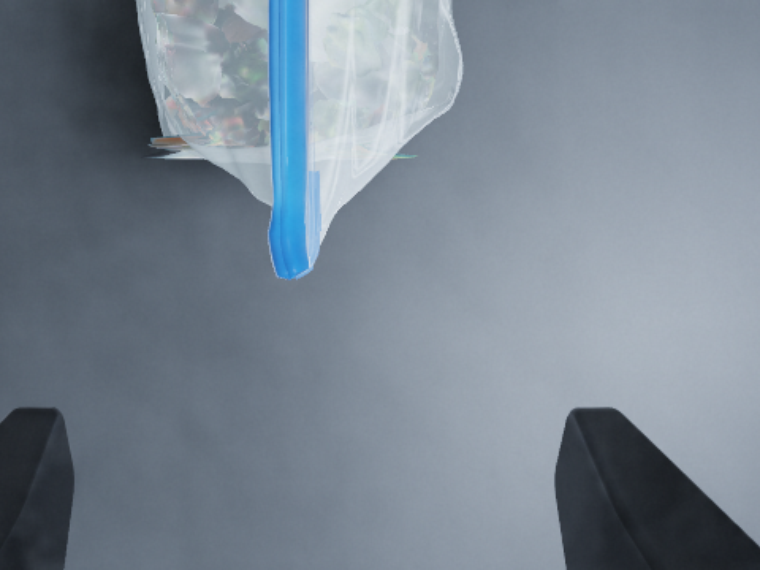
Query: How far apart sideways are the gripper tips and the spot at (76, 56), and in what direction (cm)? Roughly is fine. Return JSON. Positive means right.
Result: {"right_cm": -6}
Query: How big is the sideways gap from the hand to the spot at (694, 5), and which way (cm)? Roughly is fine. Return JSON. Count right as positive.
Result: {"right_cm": 10}
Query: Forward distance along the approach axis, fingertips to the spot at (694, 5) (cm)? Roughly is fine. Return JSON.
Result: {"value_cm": 19}
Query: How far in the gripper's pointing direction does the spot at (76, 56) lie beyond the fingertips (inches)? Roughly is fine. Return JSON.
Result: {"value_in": 7}
